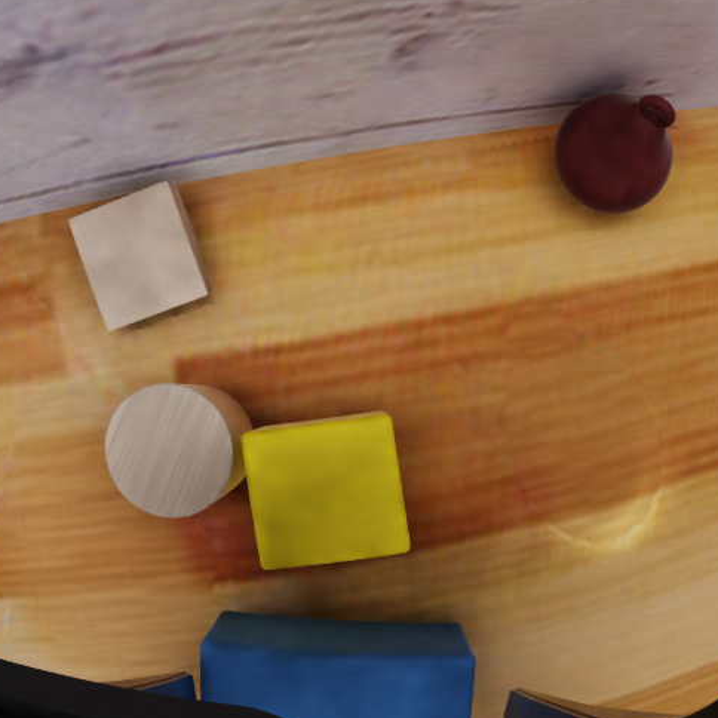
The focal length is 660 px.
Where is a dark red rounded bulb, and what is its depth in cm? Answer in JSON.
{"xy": [595, 157], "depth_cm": 15.3}
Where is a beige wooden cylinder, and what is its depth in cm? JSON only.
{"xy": [174, 433], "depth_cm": 13.8}
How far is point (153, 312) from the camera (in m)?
0.16
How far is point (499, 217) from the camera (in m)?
0.18
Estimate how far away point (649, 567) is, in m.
0.16
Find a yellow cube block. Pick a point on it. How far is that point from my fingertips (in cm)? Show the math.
Where the fingertips would meet: pixel (350, 702), depth ≈ 13.2 cm
Yellow cube block: pixel (301, 479), depth ≈ 13.5 cm
Ahead = object depth − fingertip depth = 13.5 − 13.2 = 0.3 cm
Right of the fingertips ≈ -1.0 cm
Down from the fingertips ≈ -5.6 cm
Distance = √(ahead² + right² + down²) = √(0.3² + (-1.0)² + (-5.6)²) = 5.7 cm
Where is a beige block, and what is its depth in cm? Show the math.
Position in the image: (140, 282)
Opposite edges: (120, 198), (162, 311)
Size in pixels = √((162 − 120)² + (311 − 198)²) = 121 px
Physical size ≈ 3.1 cm
Distance from the camera = focal length × physical size ÷ size in pixels = 660 × 3.1 ÷ 121 = 16.9 cm
